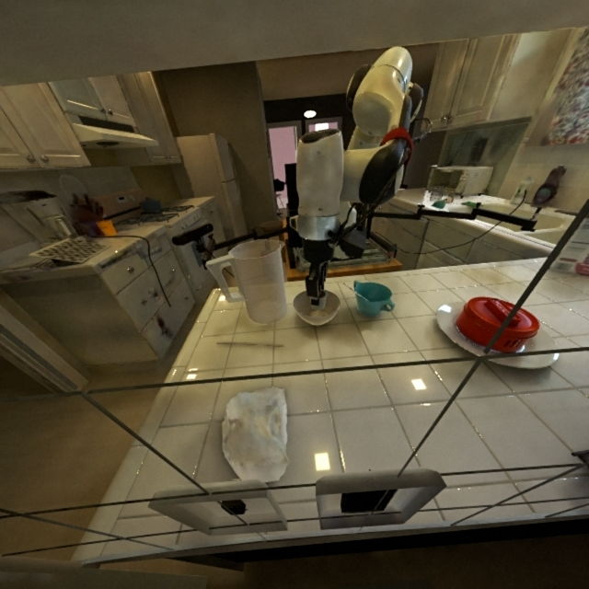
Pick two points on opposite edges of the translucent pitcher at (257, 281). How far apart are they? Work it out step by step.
Real size ≈ 16.5 cm
Edges: (218, 283), (284, 280)
Apparent size = √((284 − 218)² + (283 − 280)²) = 66 px
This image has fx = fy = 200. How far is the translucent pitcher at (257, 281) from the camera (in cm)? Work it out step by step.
Depth = focal length × real size ÷ apparent size = 200 × 16.5 ÷ 66 = 50.0 cm
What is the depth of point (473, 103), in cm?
135.9
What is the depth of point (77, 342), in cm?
141.5
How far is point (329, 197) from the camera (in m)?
0.37
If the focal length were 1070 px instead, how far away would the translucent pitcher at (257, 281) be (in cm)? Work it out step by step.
Depth = focal length × real size ÷ apparent size = 1070 × 16.5 ÷ 66 = 267.5 cm
